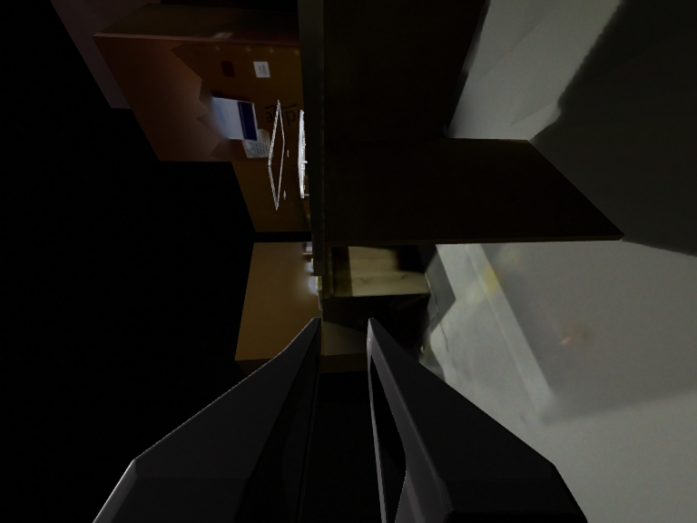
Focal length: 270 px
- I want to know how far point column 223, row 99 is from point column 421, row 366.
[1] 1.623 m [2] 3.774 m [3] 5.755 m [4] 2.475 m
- [1] 1.623 m
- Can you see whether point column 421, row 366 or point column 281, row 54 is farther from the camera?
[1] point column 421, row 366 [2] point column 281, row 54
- [2] point column 281, row 54
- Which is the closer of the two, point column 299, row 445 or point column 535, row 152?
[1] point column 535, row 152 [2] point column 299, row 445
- [2] point column 299, row 445
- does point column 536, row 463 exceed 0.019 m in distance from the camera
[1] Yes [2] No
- [1] Yes
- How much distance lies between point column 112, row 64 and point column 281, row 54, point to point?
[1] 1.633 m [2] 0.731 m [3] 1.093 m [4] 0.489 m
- [2] 0.731 m
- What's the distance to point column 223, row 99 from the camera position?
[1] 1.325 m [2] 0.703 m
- [1] 1.325 m
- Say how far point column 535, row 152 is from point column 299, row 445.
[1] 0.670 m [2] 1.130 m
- [2] 1.130 m
